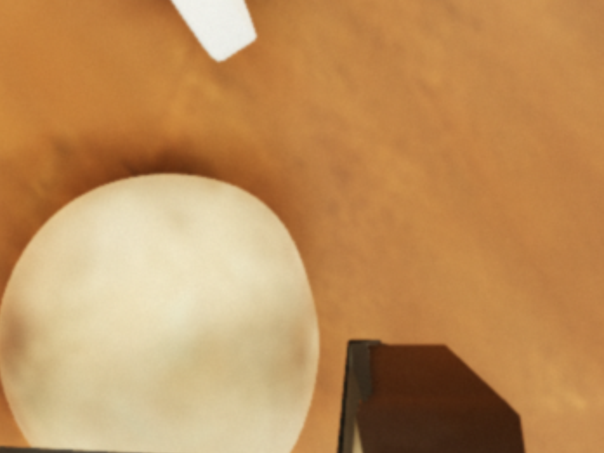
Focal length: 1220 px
### How far away does the surface at 339,39 sit from the point where this was shot? No need to be exact. Answer in a sentence.
Relative to the camera, the surface at 339,39 sits at a depth of 0.17 m.

### How far away does the surface at 242,235 sit from the point where this was shot? No need to be exact. Answer in a sentence.
Relative to the camera, the surface at 242,235 sits at a depth of 0.16 m.

### How far away does the surface at 221,164 sit from the point where this was shot? No need to be exact. Answer in a sentence.
Relative to the camera, the surface at 221,164 sits at a depth of 0.18 m.

### How far away does the surface at 327,14 sit from the point where this was shot? No need to be exact. Answer in a sentence.
Relative to the camera, the surface at 327,14 sits at a depth of 0.17 m.

### How far away does the surface at 504,422 sit from the point where this was shot? No need to be exact. Answer in a sentence.
Relative to the camera, the surface at 504,422 sits at a depth of 0.13 m.

### How far away does the surface at 445,179 sit from the point where this was shot? No need to be exact. Answer in a sentence.
Relative to the camera, the surface at 445,179 sits at a depth of 0.18 m.

### From this vantage point, how far off is the surface at 518,367? No need to be exact. Answer in a sentence.
The depth at the surface at 518,367 is 0.20 m.

### What's the distance between the surface at 518,367 and the surface at 327,14? No need to be exact. Answer in a sentence.
A string stretched from the surface at 518,367 to the surface at 327,14 would measure 0.07 m.

